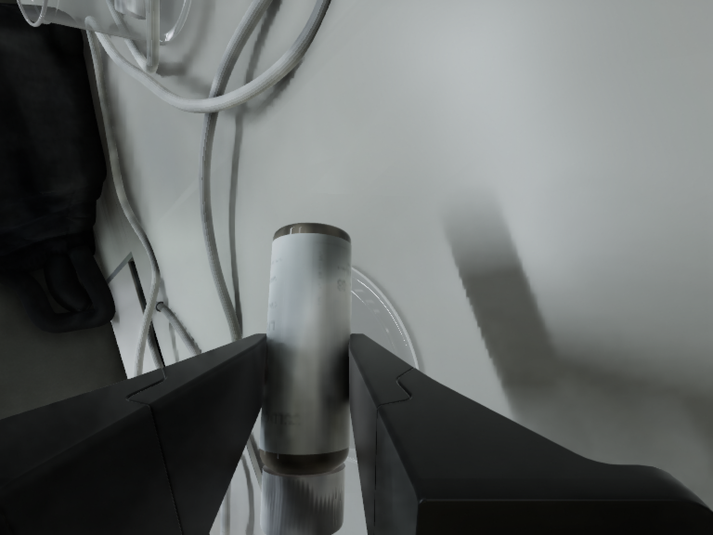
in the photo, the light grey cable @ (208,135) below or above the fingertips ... above
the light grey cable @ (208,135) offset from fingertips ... left by 0.08 metres, up by 0.05 metres, forward by 0.15 metres
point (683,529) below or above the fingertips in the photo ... below
